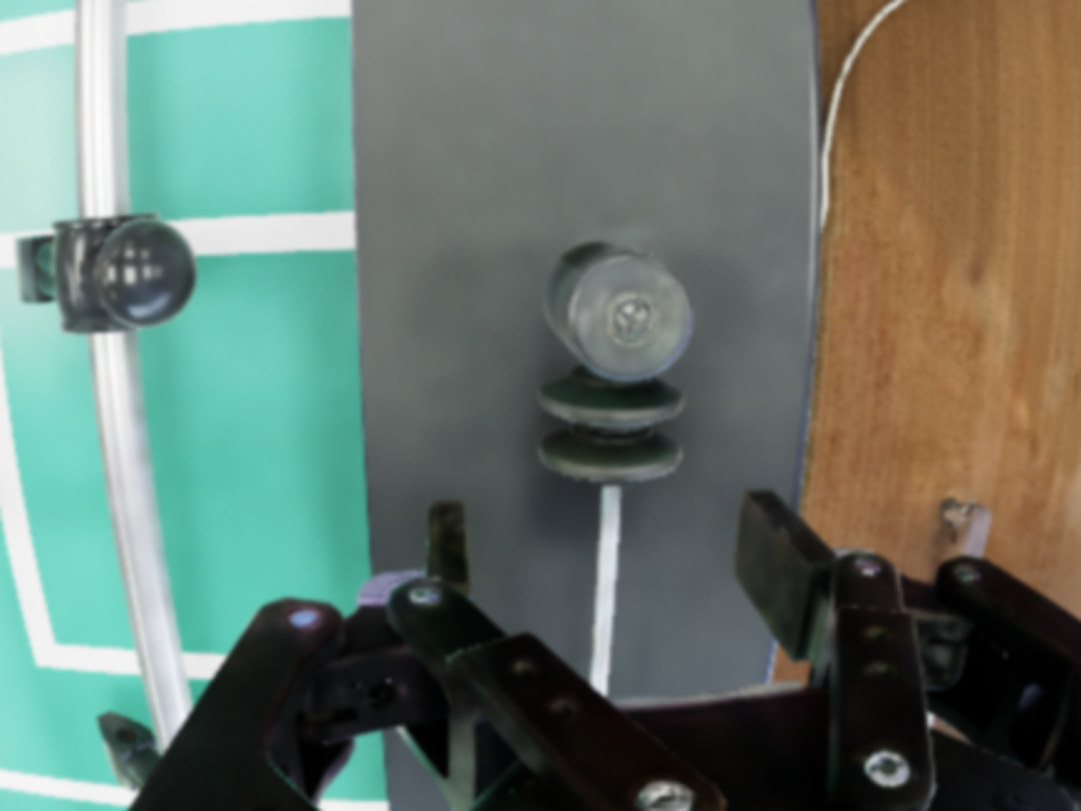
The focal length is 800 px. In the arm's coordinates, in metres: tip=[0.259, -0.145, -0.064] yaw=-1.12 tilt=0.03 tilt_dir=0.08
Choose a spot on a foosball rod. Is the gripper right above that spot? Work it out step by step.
Foosball rod: pixel (137, 261)
Spot straight below the gripper: (579, 486)
Offset right in the image ≈ -0.112 m
Offset up in the image ≈ 0.058 m
Image right, in the arm's axes = (cos(yaw), sin(yaw)) = (cos(-1.12), sin(-1.12)) = (0.436, -0.900)
Image up, in the arm's axes = (-sin(yaw), cos(yaw)) = (0.900, 0.436)
Move = offset right * image right + offset up * image up = -0.112 * (0.436, -0.900) + 0.058 * (0.900, 0.436) = (0.003, 0.126) m
Target = tip + move = (0.259, -0.145) + (0.003, 0.126) = (0.262, -0.019) m
Length of the move = sqrt(0.003^2 + 0.126^2) = 0.126 m
Lined up (within 0.02 m)? 0.126 >= 0.02, so no
